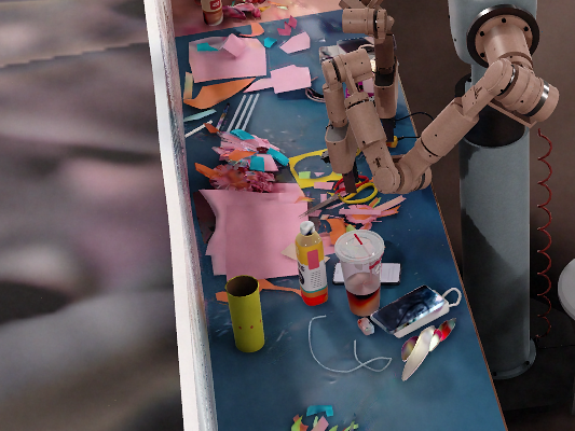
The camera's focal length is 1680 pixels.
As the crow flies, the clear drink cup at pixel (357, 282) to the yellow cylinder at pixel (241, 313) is 0.27 metres.
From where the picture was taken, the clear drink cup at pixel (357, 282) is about 3.73 metres away.
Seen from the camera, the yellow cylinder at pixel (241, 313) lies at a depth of 3.67 metres.
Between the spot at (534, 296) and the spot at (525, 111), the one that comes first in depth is the spot at (525, 111).
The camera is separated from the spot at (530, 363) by 4.60 metres.
